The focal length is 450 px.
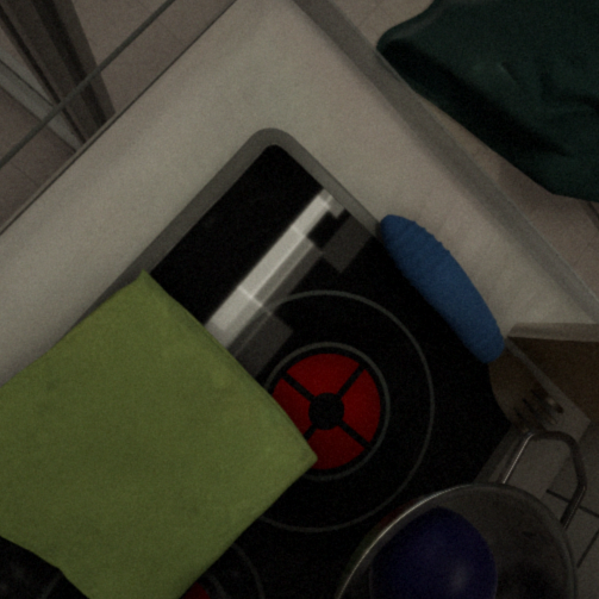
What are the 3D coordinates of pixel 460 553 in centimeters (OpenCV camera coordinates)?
(4.7, 7.4, 12.4)

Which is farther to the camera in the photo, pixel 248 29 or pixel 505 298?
pixel 505 298

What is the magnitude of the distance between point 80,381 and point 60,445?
23mm

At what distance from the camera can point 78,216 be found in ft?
0.60

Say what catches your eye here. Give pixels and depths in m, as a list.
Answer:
- green cloth [139,436]: 0.168 m

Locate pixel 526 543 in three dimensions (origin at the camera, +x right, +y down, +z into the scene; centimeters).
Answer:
(8.4, 9.0, 15.6)

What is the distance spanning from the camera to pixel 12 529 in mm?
157

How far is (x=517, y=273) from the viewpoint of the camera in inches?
8.91

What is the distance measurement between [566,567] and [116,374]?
174 millimetres

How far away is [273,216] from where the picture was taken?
0.20 metres

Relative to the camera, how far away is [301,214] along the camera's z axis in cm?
19.8

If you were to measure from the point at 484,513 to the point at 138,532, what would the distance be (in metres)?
0.13

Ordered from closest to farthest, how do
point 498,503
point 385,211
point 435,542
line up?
point 435,542
point 498,503
point 385,211

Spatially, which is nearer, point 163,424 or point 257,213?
point 163,424

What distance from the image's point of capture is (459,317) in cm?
19.4

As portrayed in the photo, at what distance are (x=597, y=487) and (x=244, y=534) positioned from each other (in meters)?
0.17

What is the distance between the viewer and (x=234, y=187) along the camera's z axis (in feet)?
0.63

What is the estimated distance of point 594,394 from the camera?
20.6cm
